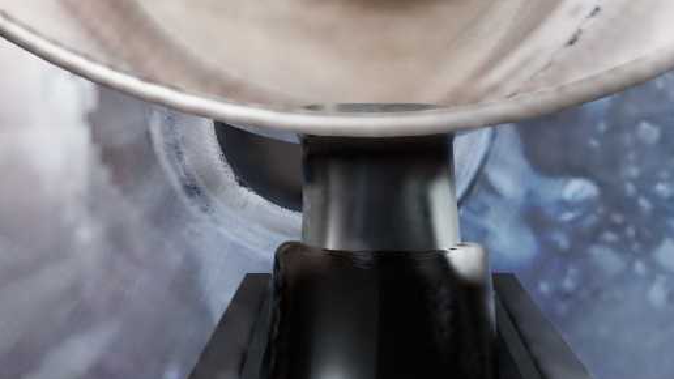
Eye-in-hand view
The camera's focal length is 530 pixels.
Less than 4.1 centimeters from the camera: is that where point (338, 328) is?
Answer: No.
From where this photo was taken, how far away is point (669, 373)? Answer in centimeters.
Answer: 14.1 centimeters.
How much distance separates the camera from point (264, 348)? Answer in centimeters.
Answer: 6.3 centimeters.
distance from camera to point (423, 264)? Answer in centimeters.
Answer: 6.5 centimeters.
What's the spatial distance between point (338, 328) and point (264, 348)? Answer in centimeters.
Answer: 0.9 centimeters.
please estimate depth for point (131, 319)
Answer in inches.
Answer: 5.9 inches.
